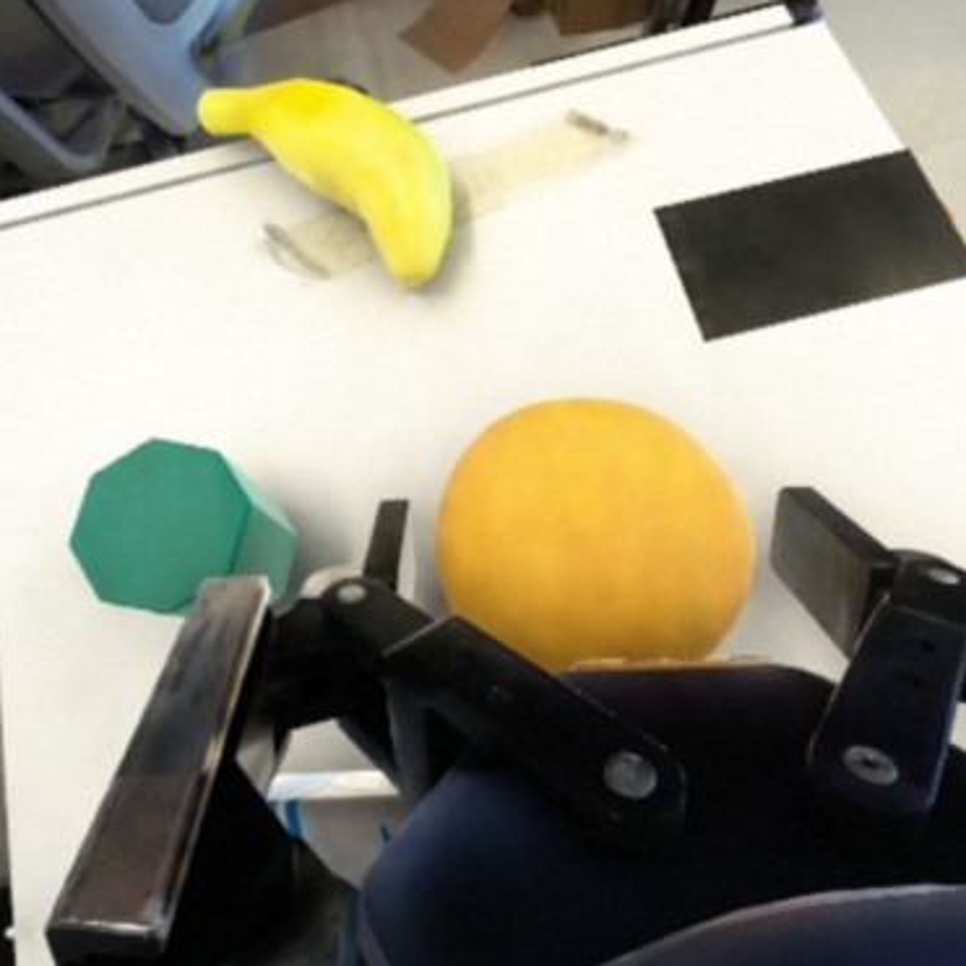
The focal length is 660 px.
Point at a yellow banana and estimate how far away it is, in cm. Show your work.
Pixel: (305, 123)
Edges: (313, 189), (380, 104)
Apparent span = √((380 − 313)² + (189 − 104)²) = 108 px
True span ≈ 3.2 cm
Depth = focal length × true span ÷ apparent span = 660 × 3.2 ÷ 108 = 19.6 cm
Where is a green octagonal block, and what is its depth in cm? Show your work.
Pixel: (204, 532)
Edges: (80, 510), (294, 552)
Apparent span = √((294 − 80)² + (552 − 510)²) = 218 px
True span ≈ 5.0 cm
Depth = focal length × true span ÷ apparent span = 660 × 5.0 ÷ 218 = 15.1 cm
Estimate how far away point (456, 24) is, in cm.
132.5
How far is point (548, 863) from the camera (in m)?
0.069
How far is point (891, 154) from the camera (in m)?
0.214
